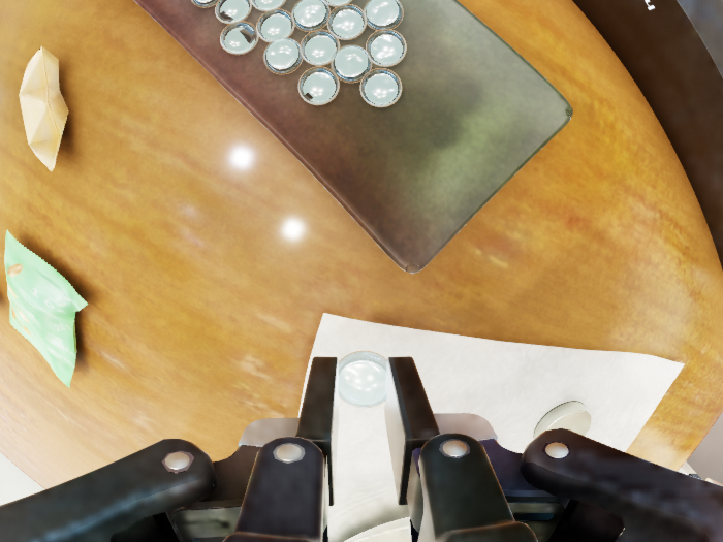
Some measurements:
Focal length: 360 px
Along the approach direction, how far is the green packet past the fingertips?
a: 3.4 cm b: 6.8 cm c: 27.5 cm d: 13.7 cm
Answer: b
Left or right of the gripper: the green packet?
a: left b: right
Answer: a
